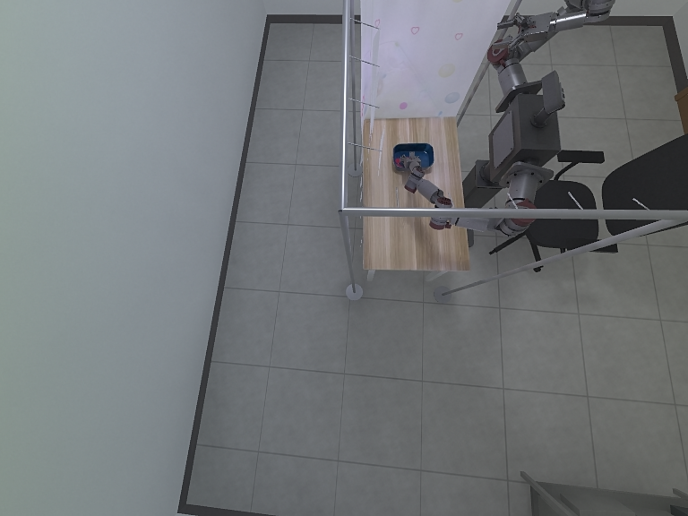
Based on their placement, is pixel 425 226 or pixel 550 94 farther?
pixel 425 226

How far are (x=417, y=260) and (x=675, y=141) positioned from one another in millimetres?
1444

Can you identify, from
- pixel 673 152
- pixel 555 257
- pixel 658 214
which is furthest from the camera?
pixel 673 152

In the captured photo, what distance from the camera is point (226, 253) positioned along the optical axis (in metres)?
2.350

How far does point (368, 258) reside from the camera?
1.588 metres

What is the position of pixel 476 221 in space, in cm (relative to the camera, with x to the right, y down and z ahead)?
(58.2, -16.0, 120.8)

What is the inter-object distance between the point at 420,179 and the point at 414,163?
0.427ft

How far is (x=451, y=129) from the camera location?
174.9 cm

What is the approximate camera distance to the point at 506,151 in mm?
1260

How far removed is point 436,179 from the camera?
1.676 m

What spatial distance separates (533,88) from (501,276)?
0.876 meters

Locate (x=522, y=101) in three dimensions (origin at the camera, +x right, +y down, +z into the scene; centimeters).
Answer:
(78.0, -68.2, 119.7)

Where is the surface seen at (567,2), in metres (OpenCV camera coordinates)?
(0.959, -1.097, 1.177)

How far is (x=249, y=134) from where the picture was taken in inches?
104.47

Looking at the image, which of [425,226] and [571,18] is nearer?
[571,18]

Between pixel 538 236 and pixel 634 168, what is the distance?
1.957ft

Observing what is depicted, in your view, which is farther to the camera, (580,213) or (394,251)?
(394,251)

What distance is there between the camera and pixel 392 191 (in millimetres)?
1674

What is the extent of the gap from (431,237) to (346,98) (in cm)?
109.3

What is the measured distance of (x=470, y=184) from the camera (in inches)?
65.97

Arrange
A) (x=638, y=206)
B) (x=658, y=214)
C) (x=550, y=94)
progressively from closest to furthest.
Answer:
1. (x=658, y=214)
2. (x=550, y=94)
3. (x=638, y=206)

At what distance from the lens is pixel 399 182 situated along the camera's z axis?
66.35 inches

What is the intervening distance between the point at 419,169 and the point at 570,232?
122.6 cm
